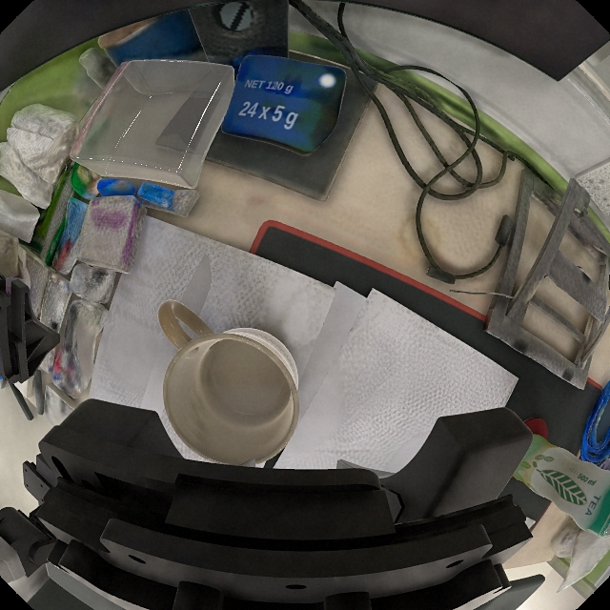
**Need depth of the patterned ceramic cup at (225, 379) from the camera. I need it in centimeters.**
24.1 cm.

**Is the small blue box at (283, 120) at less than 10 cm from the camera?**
No.

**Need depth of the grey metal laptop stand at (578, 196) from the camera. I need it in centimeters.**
18.6 cm.

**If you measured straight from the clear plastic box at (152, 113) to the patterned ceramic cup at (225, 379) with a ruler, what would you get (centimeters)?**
26.5 cm.

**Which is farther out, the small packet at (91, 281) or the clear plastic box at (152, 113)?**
The small packet.

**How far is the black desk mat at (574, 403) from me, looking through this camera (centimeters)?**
26.1 cm.

